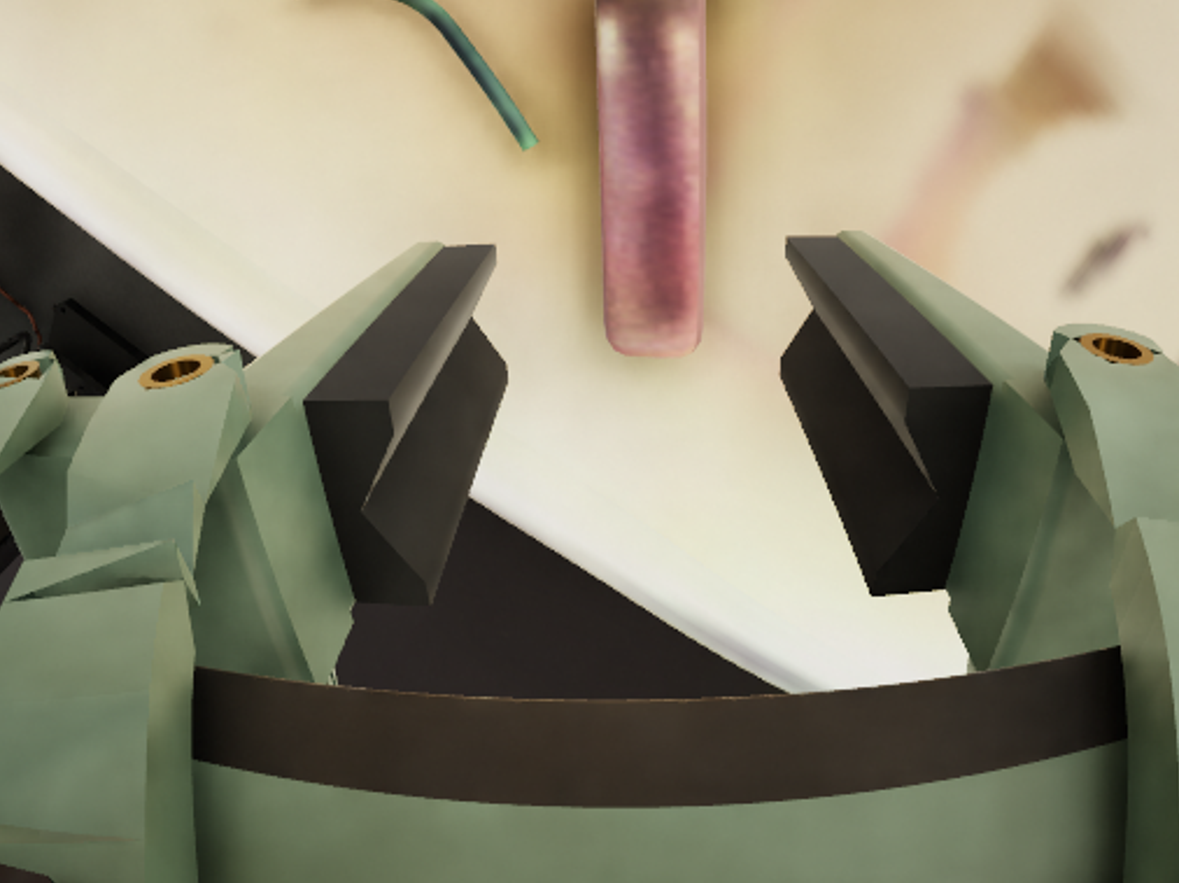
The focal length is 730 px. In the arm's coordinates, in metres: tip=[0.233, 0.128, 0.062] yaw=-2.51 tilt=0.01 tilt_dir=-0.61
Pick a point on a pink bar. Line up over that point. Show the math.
Pink bar: at (667, 213)
Going straight down, the gripper lands at: (640, 265)
Gap right in the picture: about 0.006 m
Gap up in the picture: about 0.009 m
Picture right, in the arm's axes = (cos(yaw), sin(yaw)) = (cos(-2.51), sin(-2.51)) = (-0.807, -0.590)
Picture up, in the arm's axes = (-sin(yaw), cos(yaw)) = (0.590, -0.807)
Move = gap right * picture right + gap up * picture up = 0.006 * (-0.807, -0.590) + 0.009 * (0.590, -0.807) = (0.000, -0.011) m
Goal = tip + move = (0.233, 0.128) + (0.000, -0.011) = (0.233, 0.117) m
Distance to move = sqrt(0.000^2 + (-0.011)^2) = 0.011 m
Lined up already (within 0.02 m)? 0.011 < 0.02, so yes
